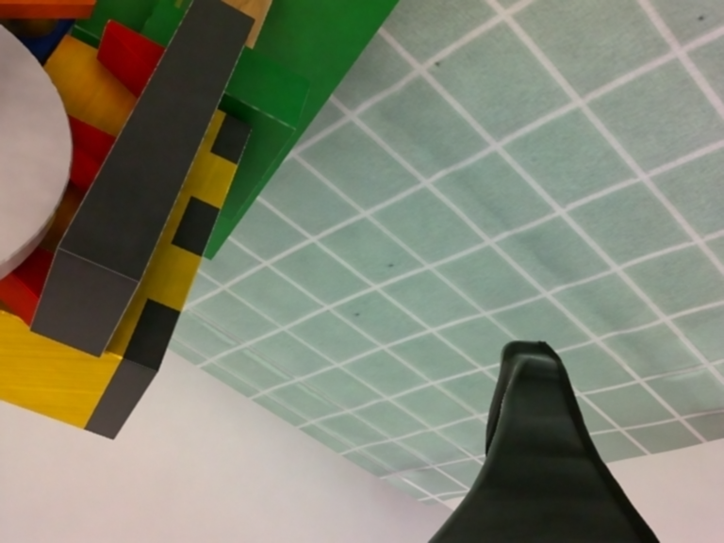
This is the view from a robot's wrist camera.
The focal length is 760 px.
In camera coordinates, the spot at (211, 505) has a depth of 0.500 meters.
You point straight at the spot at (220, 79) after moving 0.078 meters to the left and 0.043 meters up.
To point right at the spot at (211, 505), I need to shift 0.164 meters to the left and 0.282 meters down.
